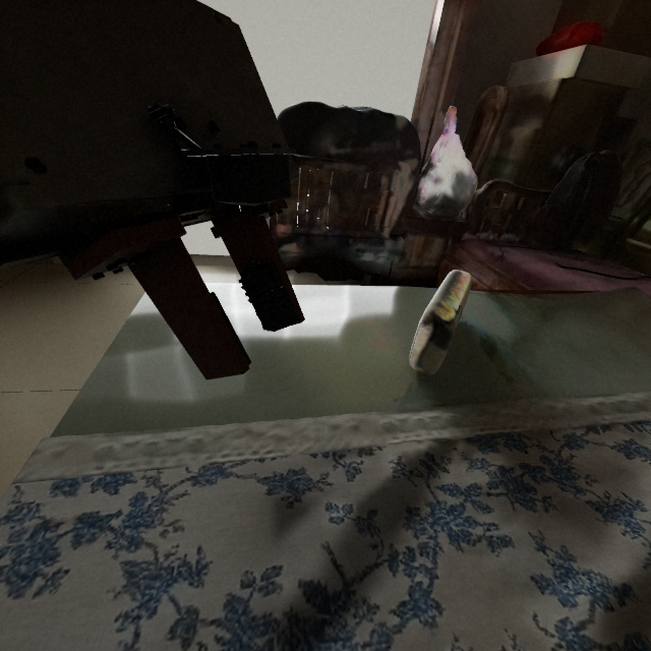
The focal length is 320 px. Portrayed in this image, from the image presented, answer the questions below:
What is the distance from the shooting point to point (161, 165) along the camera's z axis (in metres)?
0.113

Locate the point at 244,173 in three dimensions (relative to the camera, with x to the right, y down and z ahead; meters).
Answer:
(-0.029, -0.055, 0.114)

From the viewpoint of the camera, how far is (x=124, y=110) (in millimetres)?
105

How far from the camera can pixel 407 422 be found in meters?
0.295

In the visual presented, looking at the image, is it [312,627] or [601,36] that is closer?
[312,627]

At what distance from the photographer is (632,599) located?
0.190 metres

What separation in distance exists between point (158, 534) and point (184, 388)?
137 mm

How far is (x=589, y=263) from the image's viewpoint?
49.81 inches

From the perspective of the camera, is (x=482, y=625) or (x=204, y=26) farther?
(x=482, y=625)

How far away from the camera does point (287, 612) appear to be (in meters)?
0.170

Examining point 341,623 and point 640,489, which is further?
point 640,489

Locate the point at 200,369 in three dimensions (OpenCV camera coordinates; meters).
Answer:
(-0.058, 0.021, 0.148)

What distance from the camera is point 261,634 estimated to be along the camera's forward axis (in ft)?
0.534

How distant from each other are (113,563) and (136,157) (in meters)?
0.217

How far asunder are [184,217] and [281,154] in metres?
0.052

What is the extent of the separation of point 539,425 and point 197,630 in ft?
1.038

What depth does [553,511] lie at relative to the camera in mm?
237
